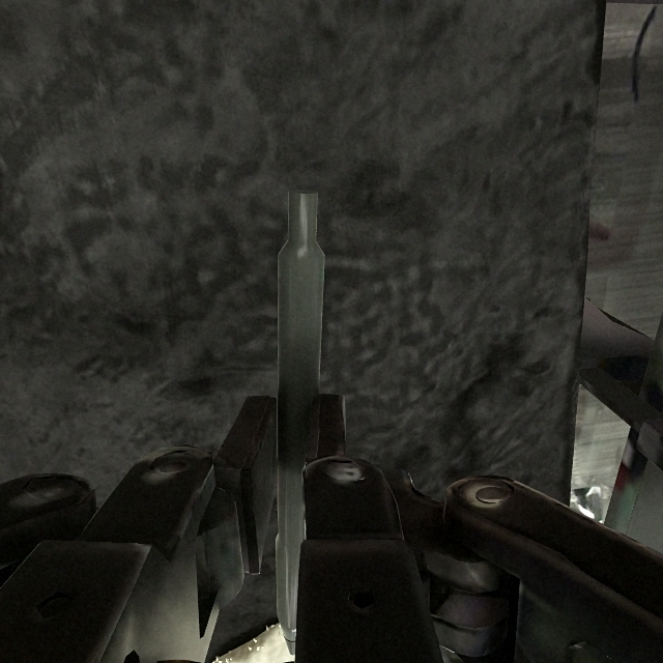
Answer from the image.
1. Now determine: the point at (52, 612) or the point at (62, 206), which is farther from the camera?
The point at (62, 206).
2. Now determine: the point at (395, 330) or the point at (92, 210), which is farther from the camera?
The point at (395, 330).
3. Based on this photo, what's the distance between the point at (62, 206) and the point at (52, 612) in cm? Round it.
14 centimetres.
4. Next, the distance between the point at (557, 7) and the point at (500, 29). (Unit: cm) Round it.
2 centimetres.
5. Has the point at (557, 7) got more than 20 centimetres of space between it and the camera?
No.
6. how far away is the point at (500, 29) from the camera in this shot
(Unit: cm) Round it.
14 centimetres.
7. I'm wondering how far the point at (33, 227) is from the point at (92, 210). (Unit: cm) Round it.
2 centimetres.
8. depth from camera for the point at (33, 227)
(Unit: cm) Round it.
15 centimetres.
